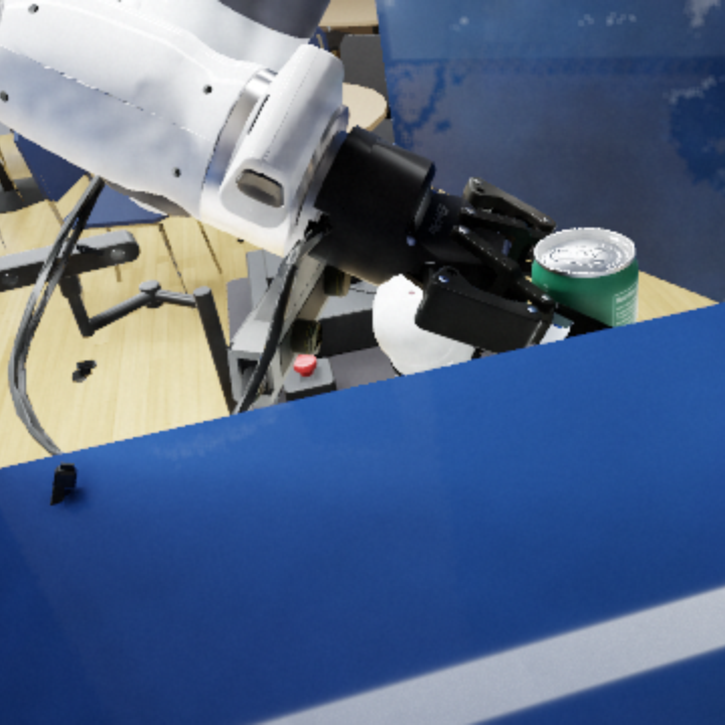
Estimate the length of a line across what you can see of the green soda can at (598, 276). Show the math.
Actual size ≈ 5.6 cm
Edge pixels: (532, 276), (637, 276)
Size in the image = 637 - 532 = 105 px
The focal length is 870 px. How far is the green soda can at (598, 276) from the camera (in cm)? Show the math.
Distance from the camera = focal length × actual size / size in the image = 870 × 5.6 / 105 = 46.4 cm
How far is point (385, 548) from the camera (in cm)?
28.9
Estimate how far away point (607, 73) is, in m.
0.537
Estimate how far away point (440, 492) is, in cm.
31.0
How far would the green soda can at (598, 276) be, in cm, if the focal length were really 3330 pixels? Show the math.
Distance from the camera = focal length × actual size / size in the image = 3330 × 5.6 / 105 = 177.6 cm
